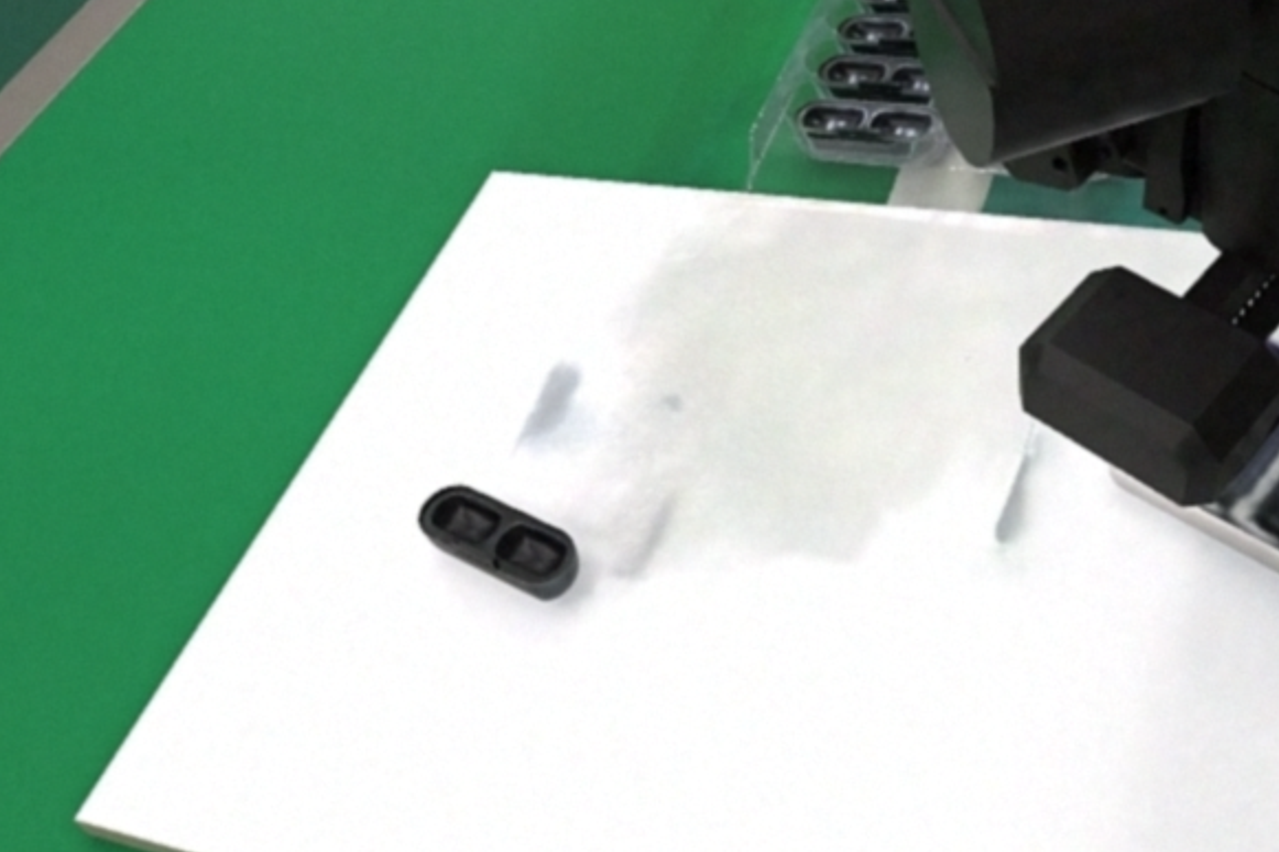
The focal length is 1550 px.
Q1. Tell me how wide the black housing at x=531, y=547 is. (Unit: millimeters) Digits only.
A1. 25

